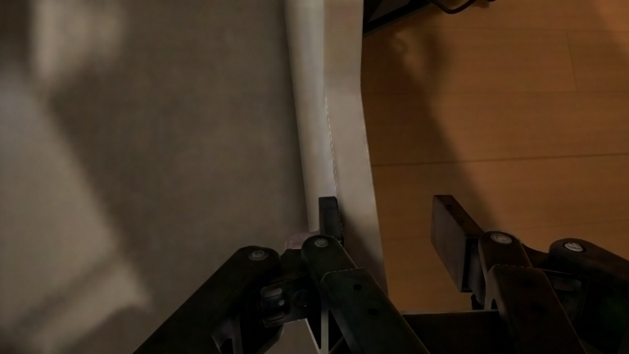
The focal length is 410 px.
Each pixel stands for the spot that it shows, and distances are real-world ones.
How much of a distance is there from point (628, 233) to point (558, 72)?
367 millimetres

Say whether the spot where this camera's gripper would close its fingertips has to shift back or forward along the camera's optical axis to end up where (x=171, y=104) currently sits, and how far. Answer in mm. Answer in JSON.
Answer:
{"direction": "forward", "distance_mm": 56}

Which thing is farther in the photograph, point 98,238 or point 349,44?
point 98,238

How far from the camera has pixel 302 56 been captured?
203 mm

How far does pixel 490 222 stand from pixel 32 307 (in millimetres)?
767

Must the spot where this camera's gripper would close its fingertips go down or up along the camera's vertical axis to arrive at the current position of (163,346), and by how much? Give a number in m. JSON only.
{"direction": "down", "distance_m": 0.017}

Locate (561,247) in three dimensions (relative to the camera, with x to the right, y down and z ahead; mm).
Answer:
(71, 20, 118)

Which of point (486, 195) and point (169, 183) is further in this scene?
point (486, 195)

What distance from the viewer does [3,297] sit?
19.8 centimetres

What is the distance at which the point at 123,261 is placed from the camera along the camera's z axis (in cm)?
21.0

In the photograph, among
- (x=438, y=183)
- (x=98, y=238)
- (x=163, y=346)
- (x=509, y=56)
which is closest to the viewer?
(x=163, y=346)

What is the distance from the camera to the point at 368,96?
787mm

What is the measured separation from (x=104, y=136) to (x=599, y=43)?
105.0cm

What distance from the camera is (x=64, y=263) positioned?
0.20 meters

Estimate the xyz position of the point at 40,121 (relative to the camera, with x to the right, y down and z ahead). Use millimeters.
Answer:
(-142, -29, 213)

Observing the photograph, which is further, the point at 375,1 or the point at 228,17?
the point at 375,1

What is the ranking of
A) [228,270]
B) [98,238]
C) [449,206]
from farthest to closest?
[98,238], [449,206], [228,270]

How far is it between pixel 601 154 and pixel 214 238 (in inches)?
36.58

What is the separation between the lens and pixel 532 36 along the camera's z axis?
2.877 ft

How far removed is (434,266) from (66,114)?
2.242 feet

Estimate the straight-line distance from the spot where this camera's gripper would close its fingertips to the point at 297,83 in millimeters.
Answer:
94

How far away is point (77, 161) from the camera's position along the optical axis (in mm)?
213

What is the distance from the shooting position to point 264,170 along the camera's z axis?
230 mm

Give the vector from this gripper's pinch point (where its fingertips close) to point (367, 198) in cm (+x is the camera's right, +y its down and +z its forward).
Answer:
(-0.8, -0.8, -0.7)

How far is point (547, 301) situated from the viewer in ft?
0.29

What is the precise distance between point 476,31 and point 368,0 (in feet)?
1.05

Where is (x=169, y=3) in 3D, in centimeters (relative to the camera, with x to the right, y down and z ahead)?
(-8.3, -9.9, 23.5)
